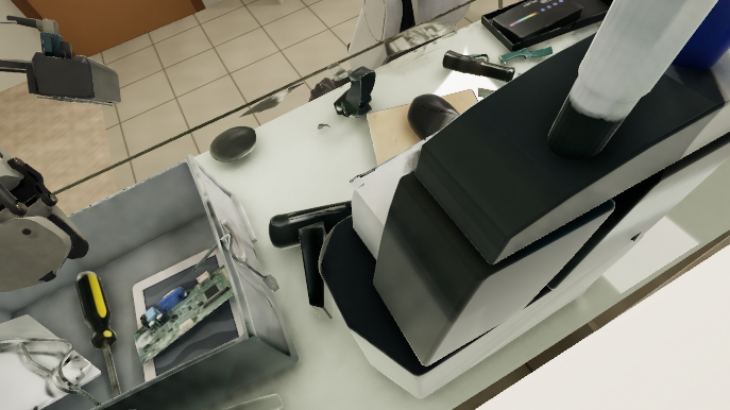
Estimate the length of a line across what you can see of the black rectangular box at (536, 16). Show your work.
Actual size ≈ 12.6 cm
Edge pixels: (498, 30), (574, 3)
Size in pixels = √((574 - 498)² + (30 - 3)²) = 81 px
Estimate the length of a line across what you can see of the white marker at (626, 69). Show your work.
Actual size ≈ 2.0 cm
Edge pixels: (591, 43), (652, 89)
Size in pixels = √((652 - 591)² + (89 - 43)²) = 76 px
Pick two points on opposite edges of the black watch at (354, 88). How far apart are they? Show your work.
Actual size ≈ 6.5 cm
Edge pixels: (351, 116), (357, 68)
Size in pixels = √((357 - 351)² + (116 - 68)²) = 48 px
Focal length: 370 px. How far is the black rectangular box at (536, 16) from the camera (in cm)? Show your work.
Depth = focal length × actual size / size in pixels = 370 × 12.6 / 81 = 57.6 cm
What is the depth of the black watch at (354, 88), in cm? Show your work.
Depth = focal length × actual size / size in pixels = 370 × 6.5 / 48 = 50.1 cm
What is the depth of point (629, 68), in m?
0.094
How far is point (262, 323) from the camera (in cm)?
33.1
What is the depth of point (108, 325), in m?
0.408
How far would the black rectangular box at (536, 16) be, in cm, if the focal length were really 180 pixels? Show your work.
Depth = focal length × actual size / size in pixels = 180 × 12.6 / 81 = 28.0 cm
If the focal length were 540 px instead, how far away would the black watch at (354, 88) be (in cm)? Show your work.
Depth = focal length × actual size / size in pixels = 540 × 6.5 / 48 = 73.1 cm
